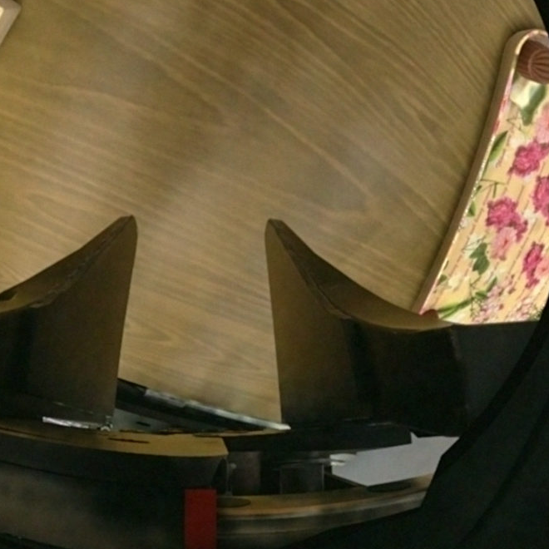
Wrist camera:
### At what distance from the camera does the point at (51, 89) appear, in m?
Around 0.151 metres.

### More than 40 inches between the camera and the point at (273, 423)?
no

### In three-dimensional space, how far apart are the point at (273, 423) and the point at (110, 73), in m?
About 0.385 metres.

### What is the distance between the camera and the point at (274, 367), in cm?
33.2 centimetres or so.

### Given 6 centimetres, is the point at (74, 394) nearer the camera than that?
no

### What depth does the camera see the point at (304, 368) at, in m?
Around 0.094 metres.

